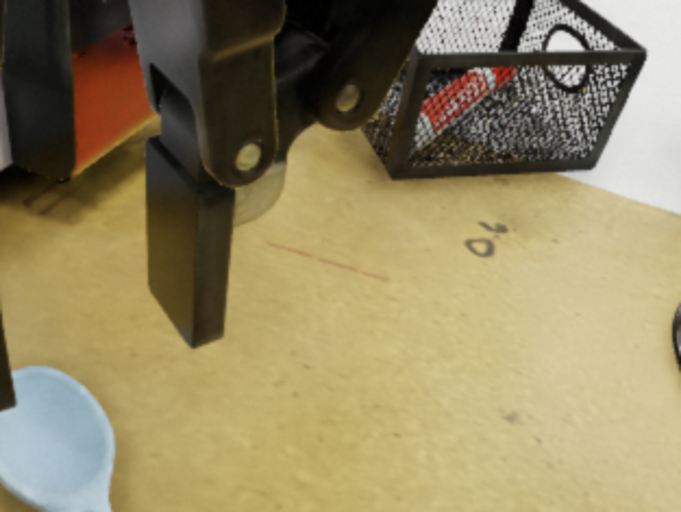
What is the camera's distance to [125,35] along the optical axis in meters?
0.266

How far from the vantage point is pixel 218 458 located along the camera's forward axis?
218 millimetres

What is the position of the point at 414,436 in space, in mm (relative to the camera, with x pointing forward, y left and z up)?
(240, -22, -58)

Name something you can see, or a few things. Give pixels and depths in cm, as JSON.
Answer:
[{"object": "black mesh basket", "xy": [442, 64], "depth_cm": 32.7}]

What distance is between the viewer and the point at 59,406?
0.701ft

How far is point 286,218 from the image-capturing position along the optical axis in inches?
12.59

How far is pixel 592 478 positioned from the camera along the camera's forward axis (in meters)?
0.242

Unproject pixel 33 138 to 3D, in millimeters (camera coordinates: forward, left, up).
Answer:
(267, 114, 43)

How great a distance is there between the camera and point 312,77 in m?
0.122

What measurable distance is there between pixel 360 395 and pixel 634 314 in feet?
0.412

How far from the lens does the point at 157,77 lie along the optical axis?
4.95 inches

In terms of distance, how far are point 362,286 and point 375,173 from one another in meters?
0.084

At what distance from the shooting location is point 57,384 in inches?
8.51
